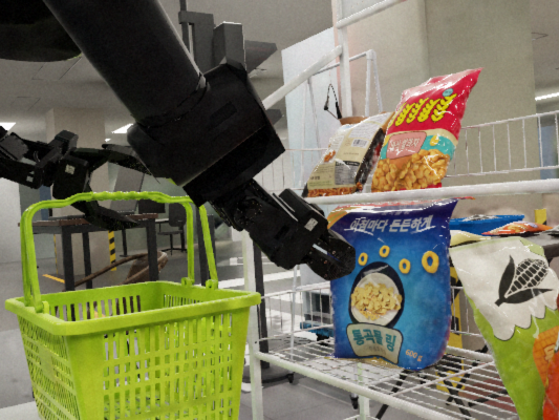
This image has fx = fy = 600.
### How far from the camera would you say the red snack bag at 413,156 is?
911 millimetres

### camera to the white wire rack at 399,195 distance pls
739 millimetres

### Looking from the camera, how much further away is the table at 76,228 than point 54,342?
1399 millimetres

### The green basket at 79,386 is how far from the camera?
666 millimetres

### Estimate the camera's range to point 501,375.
681 millimetres

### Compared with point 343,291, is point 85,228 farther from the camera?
Yes

